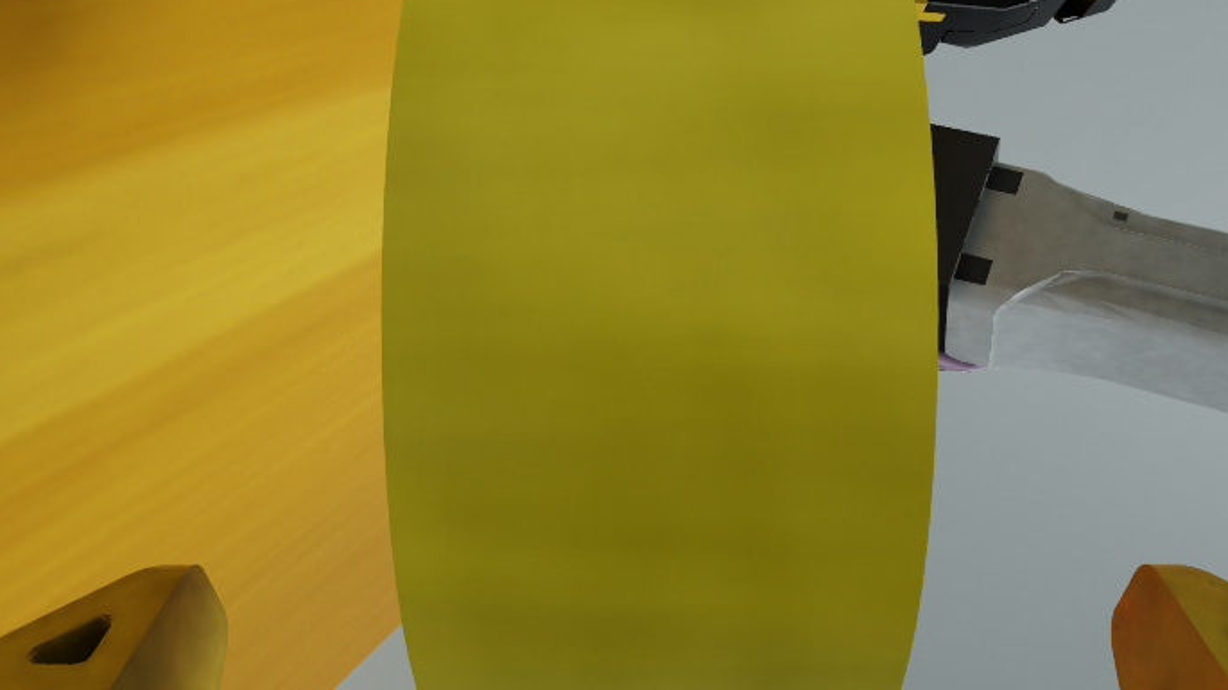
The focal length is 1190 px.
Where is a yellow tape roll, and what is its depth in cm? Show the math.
Location: (698, 296)
Endpoints: (382, 282), (937, 282)
Apparent span = 937 - 382 = 555 px
True span ≈ 4.5 cm
Depth = focal length * true span / apparent span = 1190 * 4.5 / 555 = 9.6 cm
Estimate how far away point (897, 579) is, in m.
0.10
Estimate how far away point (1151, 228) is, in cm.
40.5
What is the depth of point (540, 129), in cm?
9.9
